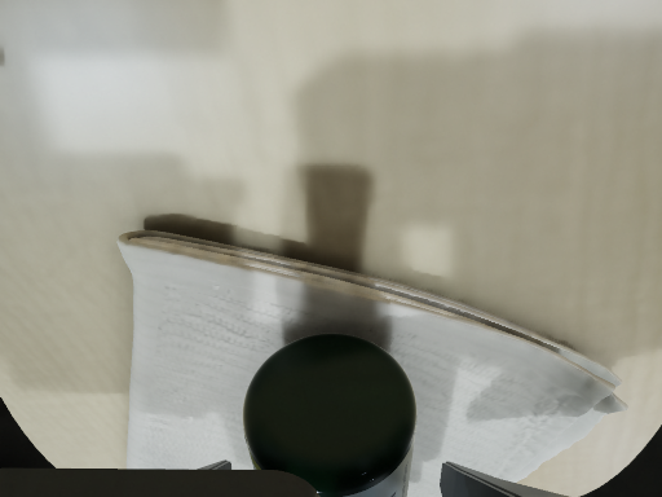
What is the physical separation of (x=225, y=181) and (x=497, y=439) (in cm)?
14.7

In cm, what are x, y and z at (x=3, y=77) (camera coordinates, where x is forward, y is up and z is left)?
(10.9, 4.4, 8.5)

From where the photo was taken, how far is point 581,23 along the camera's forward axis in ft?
0.330

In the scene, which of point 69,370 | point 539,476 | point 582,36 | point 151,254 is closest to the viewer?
point 582,36

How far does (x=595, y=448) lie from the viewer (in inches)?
8.18

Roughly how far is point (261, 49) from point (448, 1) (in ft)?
0.150

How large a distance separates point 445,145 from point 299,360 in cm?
7.6

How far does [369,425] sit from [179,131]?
0.310ft

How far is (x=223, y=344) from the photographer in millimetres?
150

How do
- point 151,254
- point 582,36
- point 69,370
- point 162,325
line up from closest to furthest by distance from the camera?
point 582,36 → point 151,254 → point 162,325 → point 69,370

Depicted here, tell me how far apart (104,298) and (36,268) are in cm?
2.4

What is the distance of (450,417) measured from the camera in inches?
6.55

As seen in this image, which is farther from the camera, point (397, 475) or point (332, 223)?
point (332, 223)

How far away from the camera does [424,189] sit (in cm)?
12.7

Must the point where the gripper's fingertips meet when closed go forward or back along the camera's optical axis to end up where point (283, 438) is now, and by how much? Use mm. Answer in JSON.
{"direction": "back", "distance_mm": 40}

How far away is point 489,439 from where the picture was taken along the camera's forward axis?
6.80 inches

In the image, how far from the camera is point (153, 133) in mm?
118

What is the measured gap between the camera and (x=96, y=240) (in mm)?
139

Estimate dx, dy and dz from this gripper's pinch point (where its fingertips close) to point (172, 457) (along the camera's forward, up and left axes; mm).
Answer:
(48, -18, 76)

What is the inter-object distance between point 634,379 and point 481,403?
0.072 metres

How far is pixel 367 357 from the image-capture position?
0.419 ft

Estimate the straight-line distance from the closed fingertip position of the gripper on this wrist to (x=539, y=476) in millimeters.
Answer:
140

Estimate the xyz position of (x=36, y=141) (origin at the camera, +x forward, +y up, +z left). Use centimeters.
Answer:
(11.9, 3.0, 8.3)

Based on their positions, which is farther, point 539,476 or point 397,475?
point 539,476

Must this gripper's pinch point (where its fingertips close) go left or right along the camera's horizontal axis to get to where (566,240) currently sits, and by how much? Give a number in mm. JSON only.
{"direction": "right", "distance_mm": 75}

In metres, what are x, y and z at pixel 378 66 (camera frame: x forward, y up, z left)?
(0.107, 0.046, -0.012)

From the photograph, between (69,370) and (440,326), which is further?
(69,370)
